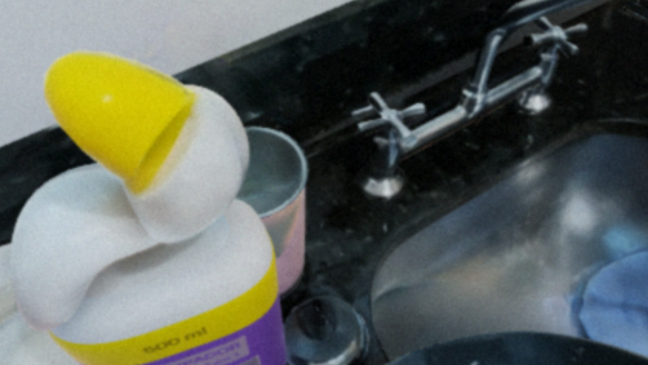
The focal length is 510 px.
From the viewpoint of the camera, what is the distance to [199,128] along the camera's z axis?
16.4 centimetres

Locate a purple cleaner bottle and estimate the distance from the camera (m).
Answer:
[143,256], 0.189 m

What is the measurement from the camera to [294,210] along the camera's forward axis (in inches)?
12.28

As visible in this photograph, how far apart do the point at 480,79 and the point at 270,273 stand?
31.7cm

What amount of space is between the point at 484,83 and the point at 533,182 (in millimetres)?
152

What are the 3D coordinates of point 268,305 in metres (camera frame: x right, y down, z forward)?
(-0.023, 0.052, 0.214)

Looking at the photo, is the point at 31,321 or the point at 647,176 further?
the point at 647,176

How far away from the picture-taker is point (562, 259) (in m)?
0.583

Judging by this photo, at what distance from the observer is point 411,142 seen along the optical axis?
38.9cm

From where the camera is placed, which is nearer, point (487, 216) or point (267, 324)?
point (267, 324)

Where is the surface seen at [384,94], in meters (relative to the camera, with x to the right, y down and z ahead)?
(0.061, -0.089, 0.522)

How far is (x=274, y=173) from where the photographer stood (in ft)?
1.180

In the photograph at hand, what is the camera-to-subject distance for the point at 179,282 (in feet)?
0.601

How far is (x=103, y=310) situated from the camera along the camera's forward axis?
17.7cm

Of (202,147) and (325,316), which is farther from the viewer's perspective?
(325,316)

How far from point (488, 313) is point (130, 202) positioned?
45.5cm

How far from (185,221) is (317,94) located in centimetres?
37.5

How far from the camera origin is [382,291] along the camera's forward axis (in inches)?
18.76
